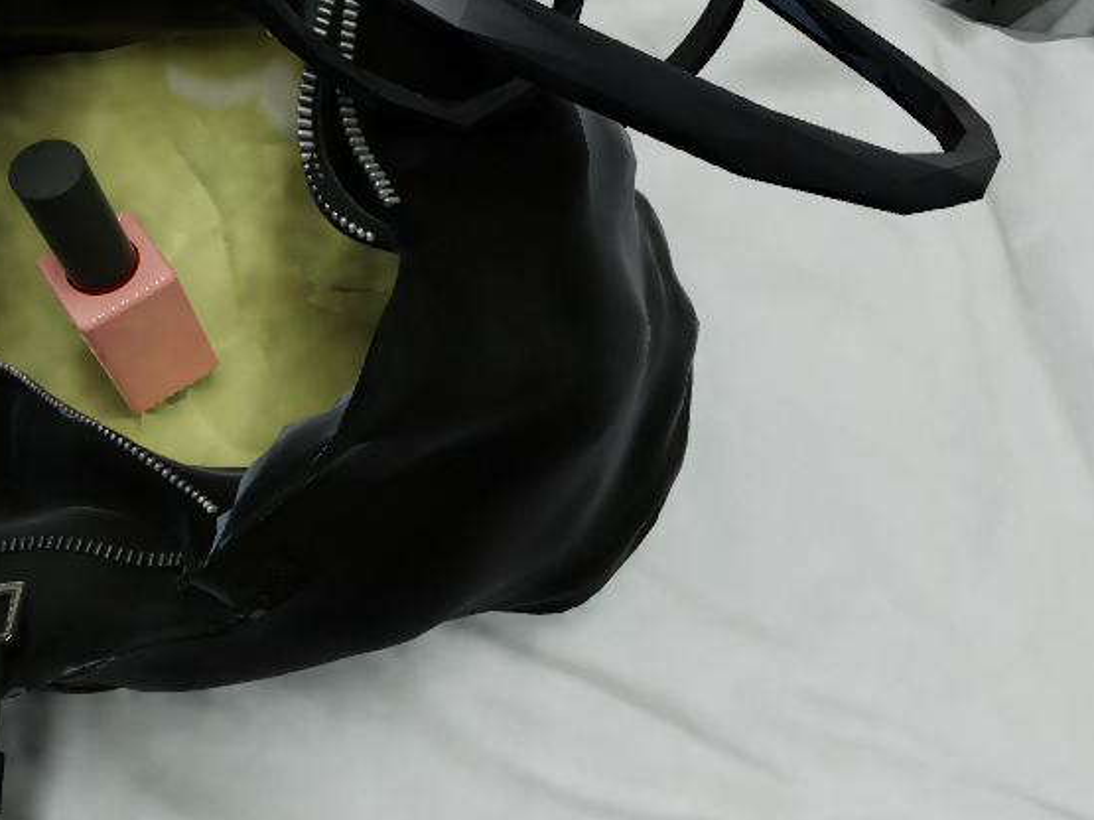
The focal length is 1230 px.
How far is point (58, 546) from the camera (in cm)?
26.1
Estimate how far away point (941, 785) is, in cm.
36.2
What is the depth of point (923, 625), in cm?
38.4
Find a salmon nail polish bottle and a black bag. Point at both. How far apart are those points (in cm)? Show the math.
Salmon nail polish bottle: pixel (133, 343), depth ≈ 30.7 cm
Black bag: pixel (503, 274), depth ≈ 22.6 cm
Offset across the image ≈ 9.3 cm
Depth offset = 30.7 − 22.6 = 8.1 cm
Distance = √(offset across the image² + depth offset²) = √(9.3² + 8.1²) = 12.3 cm
